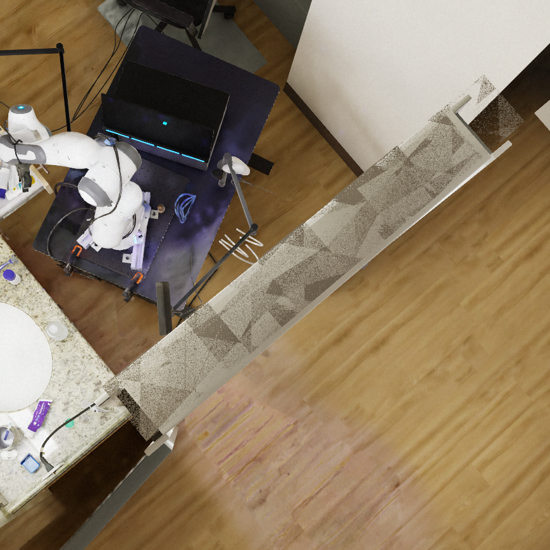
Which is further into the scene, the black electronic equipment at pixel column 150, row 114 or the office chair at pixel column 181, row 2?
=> The office chair.
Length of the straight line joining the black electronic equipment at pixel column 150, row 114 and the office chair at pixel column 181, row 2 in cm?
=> About 93 cm.
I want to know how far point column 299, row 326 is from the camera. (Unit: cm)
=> About 390 cm.
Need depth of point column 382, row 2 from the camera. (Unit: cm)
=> About 278 cm.
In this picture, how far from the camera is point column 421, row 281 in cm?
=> About 401 cm.
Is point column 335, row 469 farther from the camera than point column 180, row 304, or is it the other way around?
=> Point column 335, row 469.
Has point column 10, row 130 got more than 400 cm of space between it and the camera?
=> No.
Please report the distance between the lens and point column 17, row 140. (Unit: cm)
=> About 261 cm.
